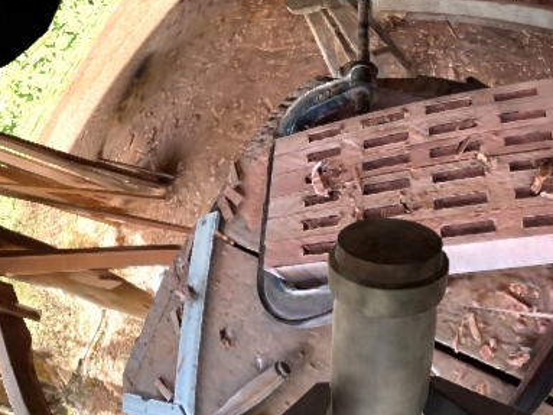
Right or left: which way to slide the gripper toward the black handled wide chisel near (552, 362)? Easy: right.
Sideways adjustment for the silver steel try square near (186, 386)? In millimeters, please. Around 194 millimeters to the left.
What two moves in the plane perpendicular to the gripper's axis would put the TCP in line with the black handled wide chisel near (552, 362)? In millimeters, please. The gripper should go 177 millimeters to the right and 74 millimeters down.
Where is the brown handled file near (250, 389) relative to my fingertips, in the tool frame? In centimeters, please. In the end effector's own frame, reaching the brown handled file near (250, 389) takes a move of 10 centimeters to the left, 15 centimeters down and 29 centimeters forward.
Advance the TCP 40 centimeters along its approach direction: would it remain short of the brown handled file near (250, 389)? no
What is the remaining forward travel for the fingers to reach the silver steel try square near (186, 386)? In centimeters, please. Estimated 34 centimeters.
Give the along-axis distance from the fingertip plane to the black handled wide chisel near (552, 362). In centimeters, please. About 17 centimeters.
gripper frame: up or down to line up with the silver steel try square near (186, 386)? It's down.
